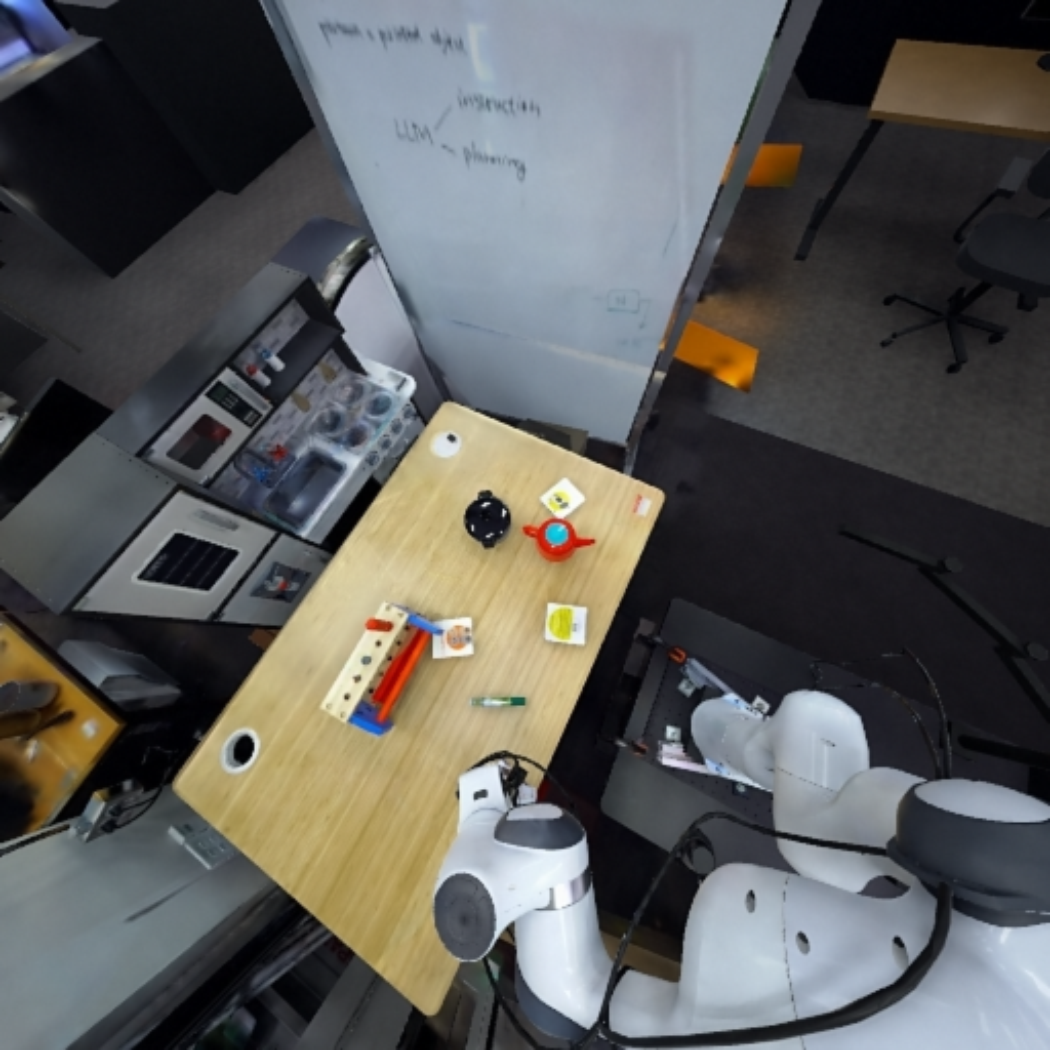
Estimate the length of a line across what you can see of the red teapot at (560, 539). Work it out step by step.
Actual span: about 10.7 cm
Endpoints: (548, 518), (570, 555)
Apparent span = sqrt((570 - 548)^2 + (555 - 518)^2) = 43 px
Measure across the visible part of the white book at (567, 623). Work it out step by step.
Actual span: about 10.1 cm
Endpoints: (545, 621), (586, 626)
Apparent span = sqrt((586 - 545)^2 + (626 - 621)^2) = 41 px
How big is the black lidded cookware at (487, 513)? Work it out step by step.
Actual span: about 12.1 cm
Endpoints: (487, 496), (487, 540)
Apparent span = 540 - 496 = 44 px
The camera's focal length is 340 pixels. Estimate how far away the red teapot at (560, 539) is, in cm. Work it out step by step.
Depth = focal length * actual span / apparent span = 340 * 10.7 / 43 = 84.6 cm
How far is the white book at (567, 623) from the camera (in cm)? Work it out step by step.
Depth = focal length * actual span / apparent span = 340 * 10.1 / 41 = 83.8 cm
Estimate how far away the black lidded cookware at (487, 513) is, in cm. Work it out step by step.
Depth = focal length * actual span / apparent span = 340 * 12.1 / 44 = 93.5 cm
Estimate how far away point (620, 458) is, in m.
2.017
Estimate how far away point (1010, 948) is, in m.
0.209
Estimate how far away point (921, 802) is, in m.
0.267
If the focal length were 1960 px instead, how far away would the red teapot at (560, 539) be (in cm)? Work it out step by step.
Depth = focal length * actual span / apparent span = 1960 * 10.7 / 43 = 487.7 cm
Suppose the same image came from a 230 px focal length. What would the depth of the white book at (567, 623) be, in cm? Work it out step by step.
Depth = focal length * actual span / apparent span = 230 * 10.1 / 41 = 56.7 cm
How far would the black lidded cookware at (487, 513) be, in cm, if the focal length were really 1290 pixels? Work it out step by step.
Depth = focal length * actual span / apparent span = 1290 * 12.1 / 44 = 354.8 cm
